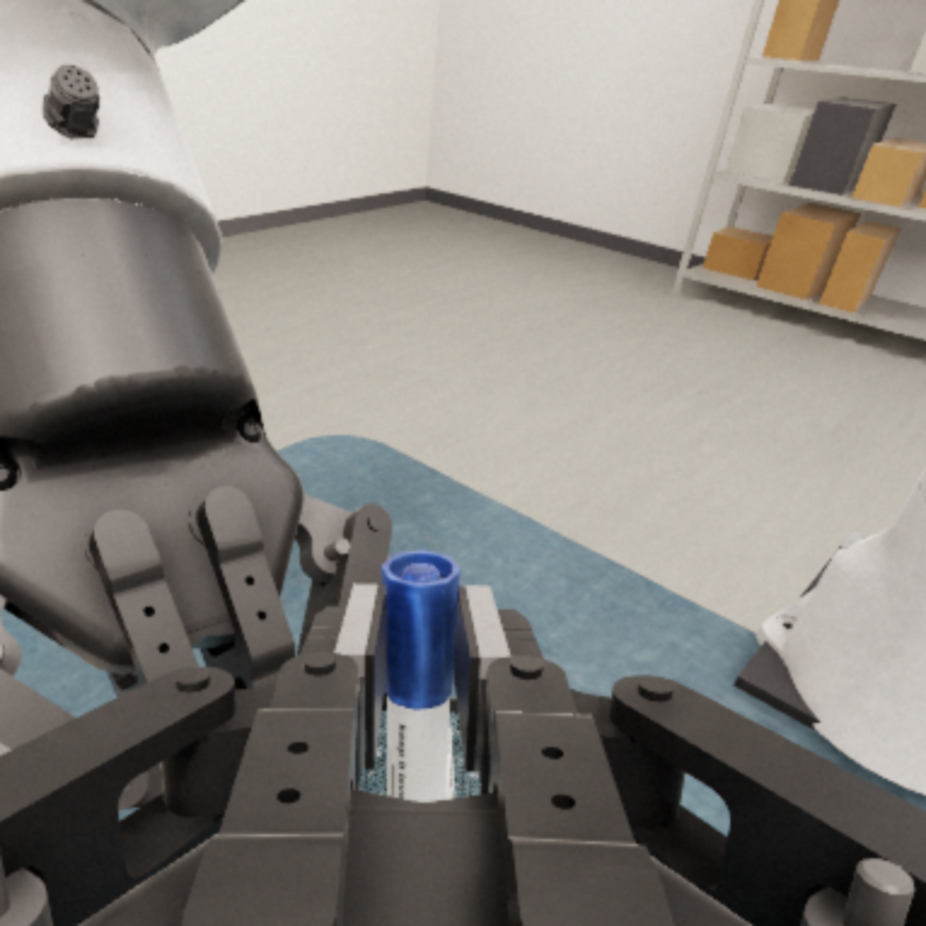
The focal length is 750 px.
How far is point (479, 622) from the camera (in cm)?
13.6
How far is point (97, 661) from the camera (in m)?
0.175
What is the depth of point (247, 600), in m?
0.183
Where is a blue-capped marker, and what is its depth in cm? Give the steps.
Position in the image: (426, 736)
Edge pixels: (387, 749), (446, 749)
Apparent size = 446 − 387 = 59 px
Physical size ≈ 1.4 cm
Distance from the camera = focal length × physical size ÷ apparent size = 750 × 1.4 ÷ 59 = 17.8 cm
